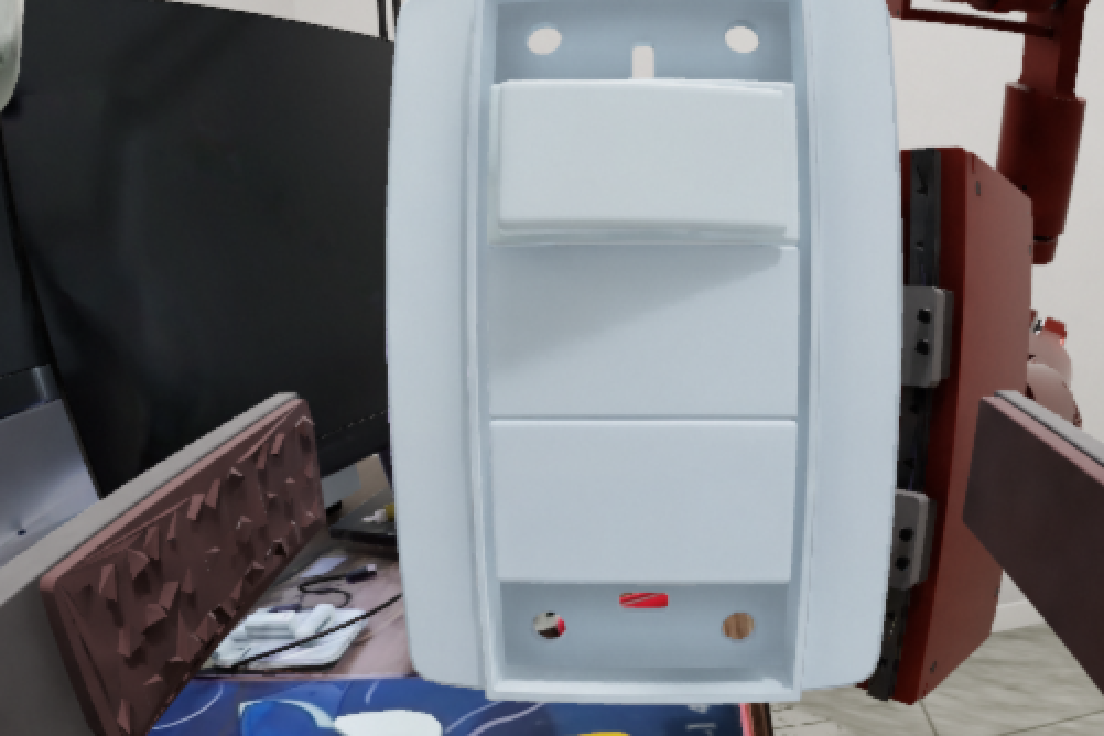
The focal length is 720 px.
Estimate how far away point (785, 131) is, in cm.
9.2
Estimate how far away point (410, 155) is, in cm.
9.8
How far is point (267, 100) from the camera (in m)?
0.435
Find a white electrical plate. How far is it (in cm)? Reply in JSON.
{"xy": [712, 333], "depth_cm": 9.7}
